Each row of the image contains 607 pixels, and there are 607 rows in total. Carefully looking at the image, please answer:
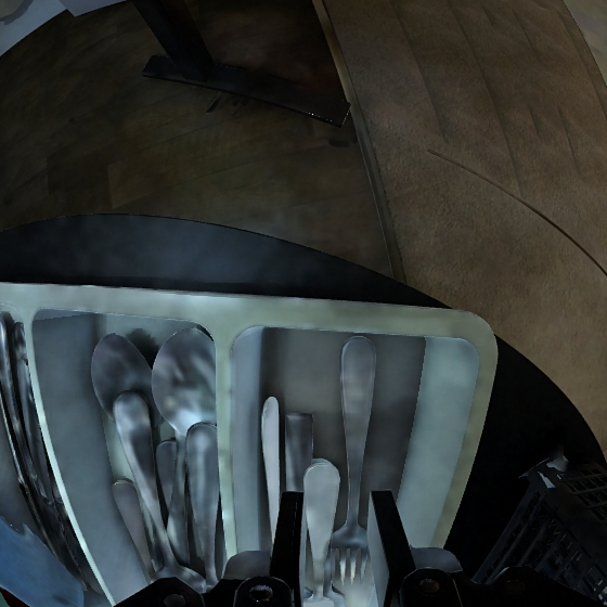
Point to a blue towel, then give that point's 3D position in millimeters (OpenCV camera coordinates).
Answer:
[49,568], at (-172, 171, 123)

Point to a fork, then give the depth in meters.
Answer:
[357,349], 0.148 meters

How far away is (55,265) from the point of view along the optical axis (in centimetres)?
15.2

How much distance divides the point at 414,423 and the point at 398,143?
0.87 meters

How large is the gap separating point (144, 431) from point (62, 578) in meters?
0.14

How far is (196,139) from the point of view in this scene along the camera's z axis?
2.760 feet

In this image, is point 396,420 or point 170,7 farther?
point 170,7

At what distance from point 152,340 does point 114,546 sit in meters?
0.14

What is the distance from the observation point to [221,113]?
0.83 metres

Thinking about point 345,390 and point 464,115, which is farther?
point 464,115

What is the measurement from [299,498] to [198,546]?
0.465 ft

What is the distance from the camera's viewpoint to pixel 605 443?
924 mm

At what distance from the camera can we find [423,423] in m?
0.14

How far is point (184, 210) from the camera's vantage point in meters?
0.86

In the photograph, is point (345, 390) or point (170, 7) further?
point (170, 7)

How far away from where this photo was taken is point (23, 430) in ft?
0.53

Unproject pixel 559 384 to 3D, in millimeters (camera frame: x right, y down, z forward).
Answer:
(893, 277, 896)

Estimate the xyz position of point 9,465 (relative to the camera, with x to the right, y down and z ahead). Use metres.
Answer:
(-0.213, 0.112, 0.152)

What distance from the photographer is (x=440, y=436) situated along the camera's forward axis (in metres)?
0.13

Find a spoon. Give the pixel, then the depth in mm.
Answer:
(181, 383), 149 mm
